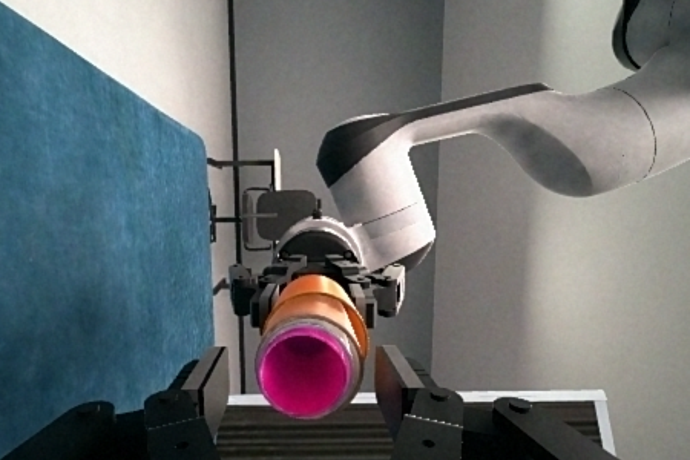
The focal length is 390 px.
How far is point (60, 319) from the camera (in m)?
0.33
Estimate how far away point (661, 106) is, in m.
0.37
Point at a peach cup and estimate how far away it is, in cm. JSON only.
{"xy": [313, 302], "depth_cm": 15.9}
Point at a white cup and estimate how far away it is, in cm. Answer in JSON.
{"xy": [313, 324], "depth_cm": 13.9}
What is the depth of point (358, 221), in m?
0.43
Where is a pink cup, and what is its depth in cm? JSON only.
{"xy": [299, 365], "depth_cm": 17.8}
